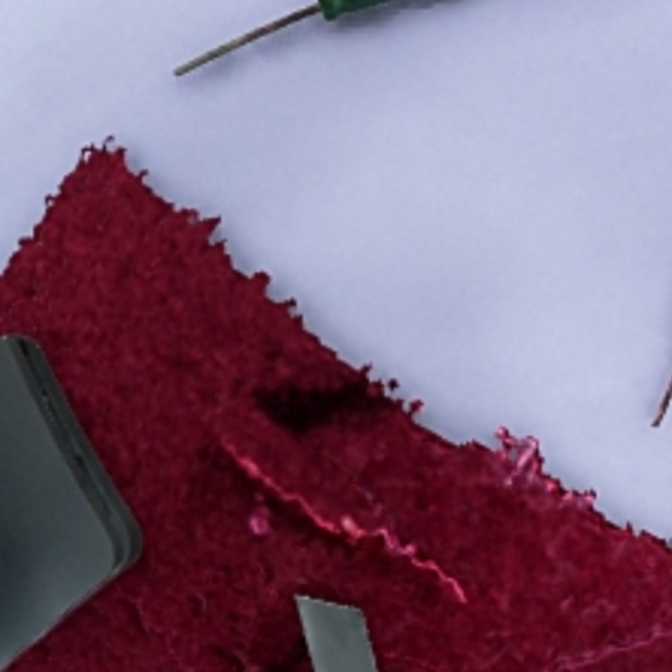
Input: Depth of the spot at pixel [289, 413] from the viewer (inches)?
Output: It's about 5.9 inches away.
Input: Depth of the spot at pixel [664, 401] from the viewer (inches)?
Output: It's about 5.1 inches away.
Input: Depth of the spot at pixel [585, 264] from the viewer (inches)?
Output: It's about 5.6 inches away.
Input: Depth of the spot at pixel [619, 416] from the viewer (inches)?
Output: It's about 5.3 inches away.
